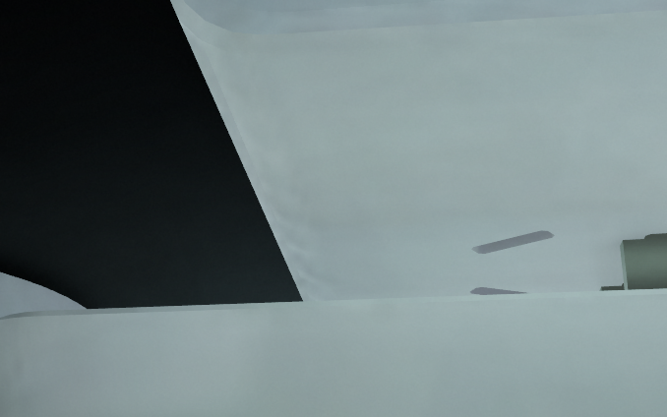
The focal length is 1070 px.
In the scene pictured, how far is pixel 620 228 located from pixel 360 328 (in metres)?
0.023

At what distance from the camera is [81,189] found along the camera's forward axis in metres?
0.128

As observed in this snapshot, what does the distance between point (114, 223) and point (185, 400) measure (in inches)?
2.52

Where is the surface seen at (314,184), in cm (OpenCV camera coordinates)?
(-0.1, -0.2, 7.5)

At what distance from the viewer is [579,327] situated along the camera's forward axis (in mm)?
77

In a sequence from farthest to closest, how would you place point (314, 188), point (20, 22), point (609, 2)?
1. point (20, 22)
2. point (314, 188)
3. point (609, 2)

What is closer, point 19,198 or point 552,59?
point 552,59

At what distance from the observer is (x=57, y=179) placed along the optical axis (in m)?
0.124

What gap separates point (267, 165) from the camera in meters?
0.074

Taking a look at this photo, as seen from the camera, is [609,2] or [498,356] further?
[498,356]

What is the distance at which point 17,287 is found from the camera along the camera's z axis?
0.456ft

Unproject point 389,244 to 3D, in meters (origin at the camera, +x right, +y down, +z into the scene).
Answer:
(0.005, 0.003, 0.087)

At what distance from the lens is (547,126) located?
0.221 ft

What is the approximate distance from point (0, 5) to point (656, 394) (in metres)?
0.063

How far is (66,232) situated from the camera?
137 mm

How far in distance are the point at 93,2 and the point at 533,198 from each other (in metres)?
0.044

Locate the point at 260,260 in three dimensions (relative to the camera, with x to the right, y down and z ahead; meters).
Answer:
(-0.011, 0.008, 0.164)

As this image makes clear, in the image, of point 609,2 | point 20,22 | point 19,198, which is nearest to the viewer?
point 609,2

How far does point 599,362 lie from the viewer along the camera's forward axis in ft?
0.251

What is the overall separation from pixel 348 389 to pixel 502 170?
0.063 ft

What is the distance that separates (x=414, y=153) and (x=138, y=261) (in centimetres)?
8.8

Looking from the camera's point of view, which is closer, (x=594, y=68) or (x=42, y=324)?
(x=594, y=68)

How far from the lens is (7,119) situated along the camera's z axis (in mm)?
110
